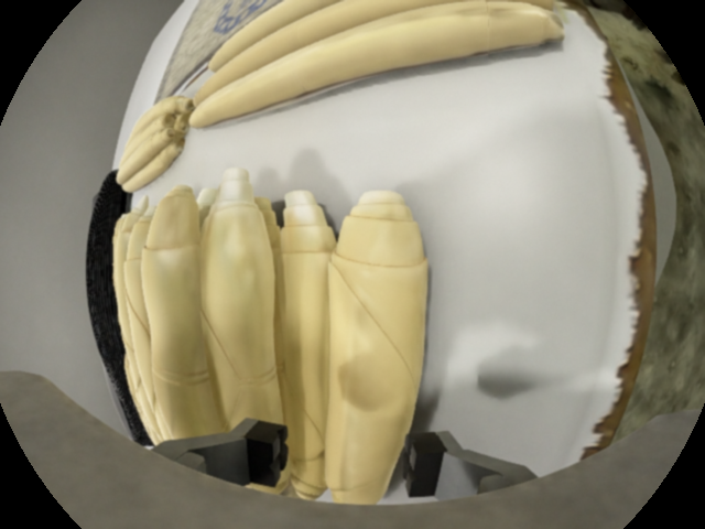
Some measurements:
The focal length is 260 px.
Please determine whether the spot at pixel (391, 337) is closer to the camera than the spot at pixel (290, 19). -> yes
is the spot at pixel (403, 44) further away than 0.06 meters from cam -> yes
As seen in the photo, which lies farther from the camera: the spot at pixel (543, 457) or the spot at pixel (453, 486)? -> The spot at pixel (543, 457) is further away.
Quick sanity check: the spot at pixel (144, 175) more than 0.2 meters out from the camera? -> yes
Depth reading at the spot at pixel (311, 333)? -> I'd estimate 0.106 meters.
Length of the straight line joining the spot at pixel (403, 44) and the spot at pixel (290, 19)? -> It's about 0.112 meters.
